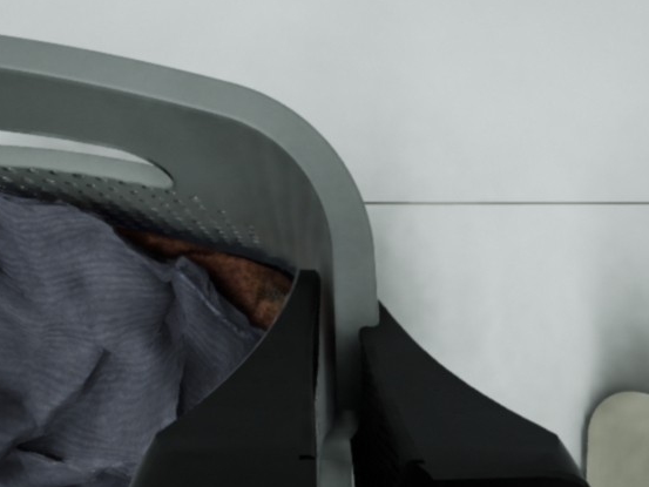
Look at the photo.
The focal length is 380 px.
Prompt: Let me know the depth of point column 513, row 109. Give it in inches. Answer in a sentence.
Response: The depth of point column 513, row 109 is 12.4 in.

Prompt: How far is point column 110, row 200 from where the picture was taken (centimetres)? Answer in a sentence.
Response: Seen from the camera, point column 110, row 200 lies at a depth of 18.8 cm.

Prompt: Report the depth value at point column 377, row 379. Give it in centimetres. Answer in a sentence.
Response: Point column 377, row 379 is at a depth of 6.2 cm.

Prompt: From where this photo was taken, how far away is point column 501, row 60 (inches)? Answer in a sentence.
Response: Point column 501, row 60 lies at roughly 12.7 in from the camera.

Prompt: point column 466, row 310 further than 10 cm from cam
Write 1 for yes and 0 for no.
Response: 1

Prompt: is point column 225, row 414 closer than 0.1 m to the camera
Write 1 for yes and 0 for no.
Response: 1

